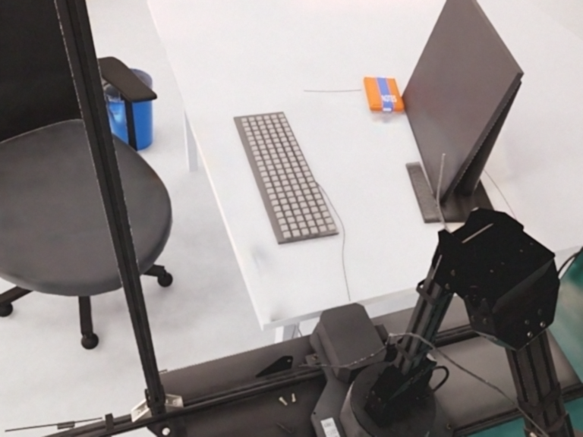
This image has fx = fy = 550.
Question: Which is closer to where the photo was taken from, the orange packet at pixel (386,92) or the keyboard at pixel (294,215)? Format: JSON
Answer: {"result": "keyboard"}

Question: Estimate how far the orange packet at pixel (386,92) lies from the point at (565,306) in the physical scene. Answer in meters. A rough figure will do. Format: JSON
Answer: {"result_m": 0.8}

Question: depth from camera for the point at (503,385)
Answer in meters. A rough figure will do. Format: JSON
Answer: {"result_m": 0.9}

